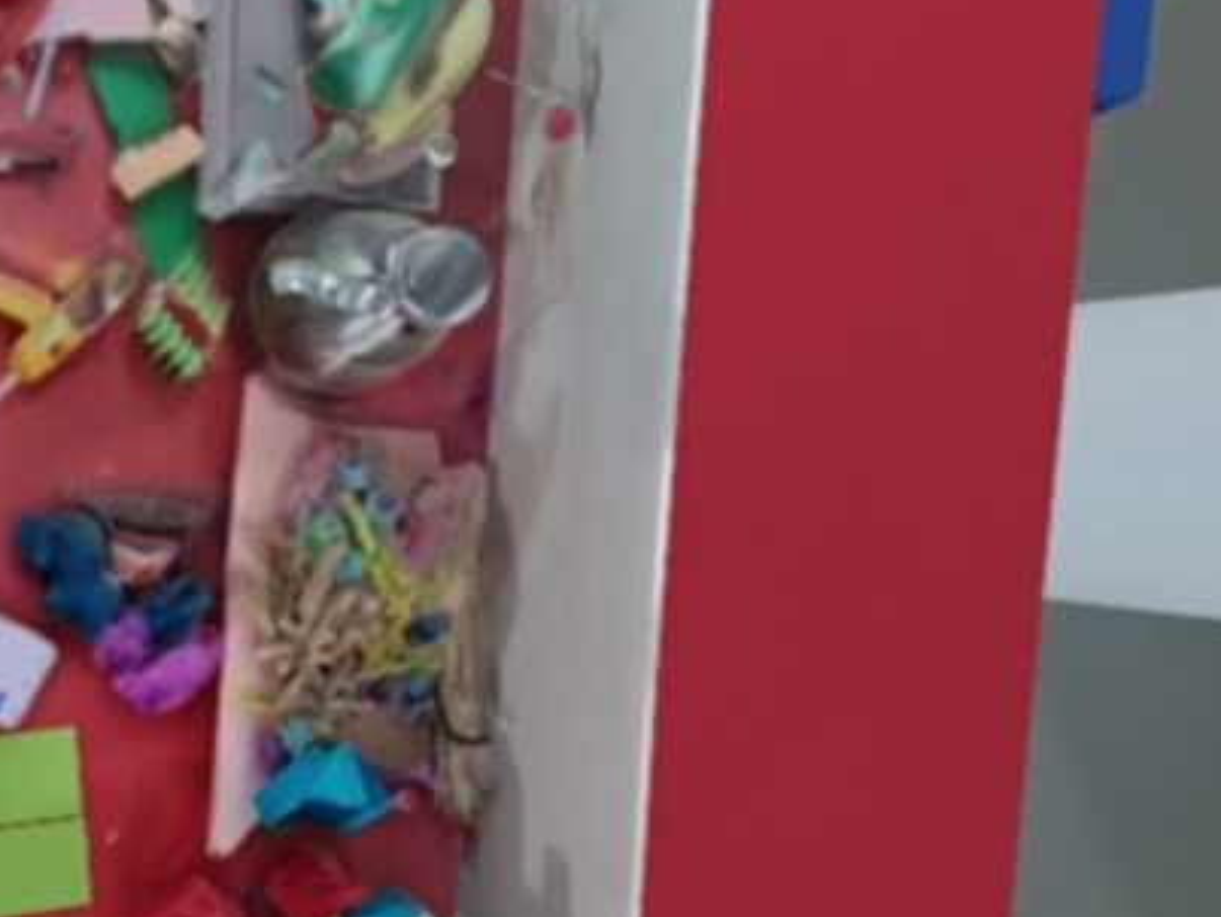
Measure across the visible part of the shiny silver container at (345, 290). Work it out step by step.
True span ≈ 14.4 cm
Edge pixels: (322, 210), (373, 385)
Span in pixels = sqrt((373 - 322)^2 + (385 - 210)^2) = 182 px
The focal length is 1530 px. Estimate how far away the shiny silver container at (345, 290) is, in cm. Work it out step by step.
Distance = focal length * true span / span in pixels = 1530 * 14.4 / 182 = 121.1 cm
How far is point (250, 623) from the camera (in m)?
1.277
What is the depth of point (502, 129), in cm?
134.2
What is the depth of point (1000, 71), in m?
1.537
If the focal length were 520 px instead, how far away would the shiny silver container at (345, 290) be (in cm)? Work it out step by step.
Distance = focal length * true span / span in pixels = 520 * 14.4 / 182 = 41.1 cm
